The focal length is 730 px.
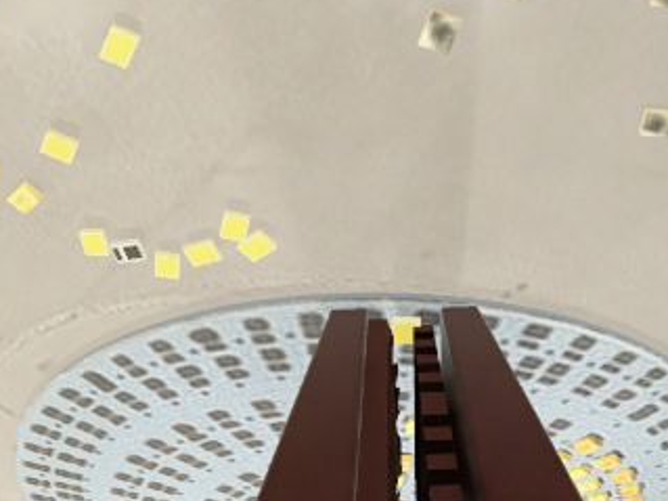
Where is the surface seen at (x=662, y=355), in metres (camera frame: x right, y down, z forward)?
(0.044, 0.014, 0.091)

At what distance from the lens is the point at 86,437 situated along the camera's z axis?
11.1cm

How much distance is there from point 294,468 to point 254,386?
0.054 m

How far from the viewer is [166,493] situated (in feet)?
0.404

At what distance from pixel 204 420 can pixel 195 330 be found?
0.069 feet

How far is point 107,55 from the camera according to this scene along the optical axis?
2.50 inches

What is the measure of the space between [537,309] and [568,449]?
3.4 centimetres

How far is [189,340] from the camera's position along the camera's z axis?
9.2 cm

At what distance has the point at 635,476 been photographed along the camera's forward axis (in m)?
0.112

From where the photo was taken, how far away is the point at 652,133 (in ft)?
0.220

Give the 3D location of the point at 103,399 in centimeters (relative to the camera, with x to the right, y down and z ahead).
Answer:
(-3.4, 2.1, 10.2)

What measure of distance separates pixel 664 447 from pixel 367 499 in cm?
8.4

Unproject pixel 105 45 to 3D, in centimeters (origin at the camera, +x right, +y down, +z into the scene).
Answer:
(-2.1, -1.9, 6.3)

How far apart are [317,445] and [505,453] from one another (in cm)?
1.3

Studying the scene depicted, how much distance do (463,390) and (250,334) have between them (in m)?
0.041

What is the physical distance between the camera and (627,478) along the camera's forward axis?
0.113 metres

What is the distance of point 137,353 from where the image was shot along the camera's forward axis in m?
0.094

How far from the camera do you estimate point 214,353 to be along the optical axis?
9.3 cm
